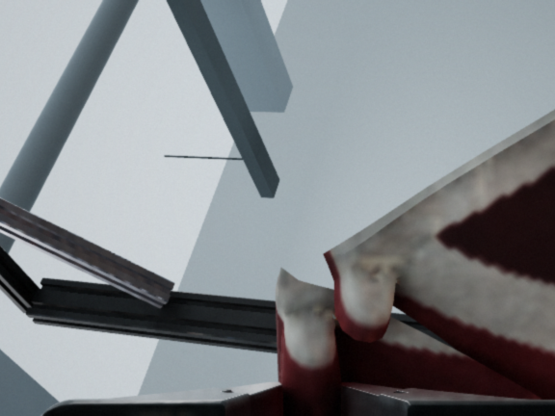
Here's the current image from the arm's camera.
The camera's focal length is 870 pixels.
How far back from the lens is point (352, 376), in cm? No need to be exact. 20 centimeters
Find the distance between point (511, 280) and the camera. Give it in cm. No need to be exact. 17 centimeters
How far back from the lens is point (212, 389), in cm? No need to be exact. 16 centimeters
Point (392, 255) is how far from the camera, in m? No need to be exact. 0.17 meters
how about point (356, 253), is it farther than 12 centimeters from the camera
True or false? True
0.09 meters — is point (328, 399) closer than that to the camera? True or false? False
